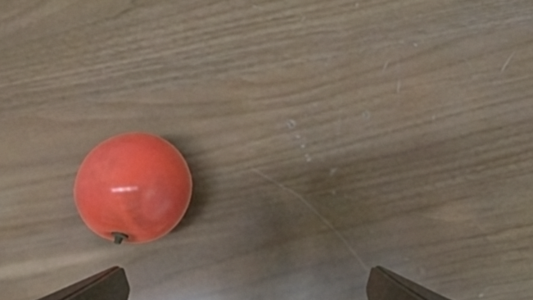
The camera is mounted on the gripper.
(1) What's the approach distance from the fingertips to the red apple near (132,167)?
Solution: 7.3 cm
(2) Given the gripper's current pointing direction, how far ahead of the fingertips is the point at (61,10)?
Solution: 20.0 cm
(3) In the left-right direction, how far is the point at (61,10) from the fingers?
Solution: Left: 12.4 cm
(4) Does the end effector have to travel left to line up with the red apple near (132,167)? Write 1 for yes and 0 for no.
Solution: 1
